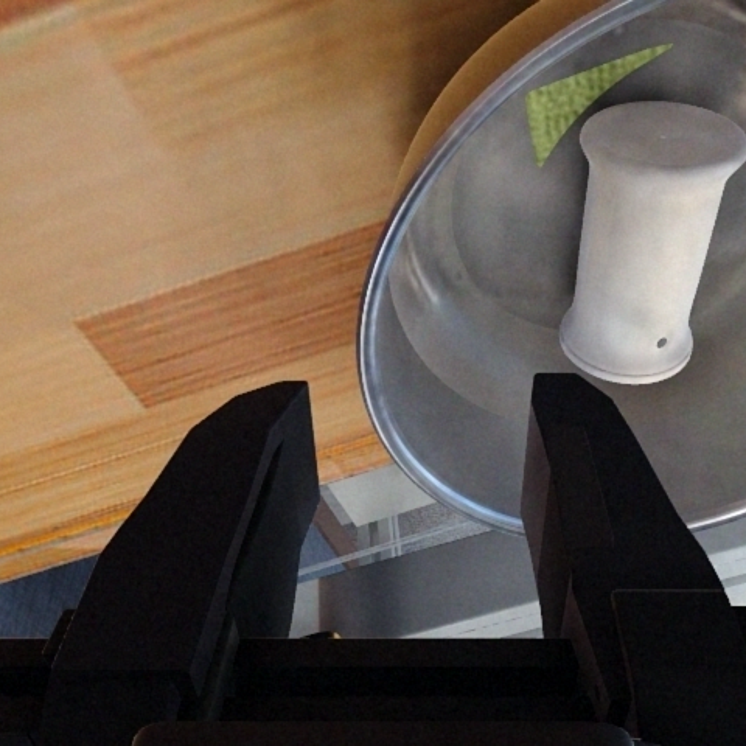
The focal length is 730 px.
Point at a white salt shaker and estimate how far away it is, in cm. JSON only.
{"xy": [644, 249], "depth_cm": 13.7}
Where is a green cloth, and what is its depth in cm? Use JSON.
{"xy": [554, 106], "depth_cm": 14.5}
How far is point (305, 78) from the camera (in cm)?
14.1
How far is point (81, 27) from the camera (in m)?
0.129
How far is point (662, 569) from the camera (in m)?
0.077
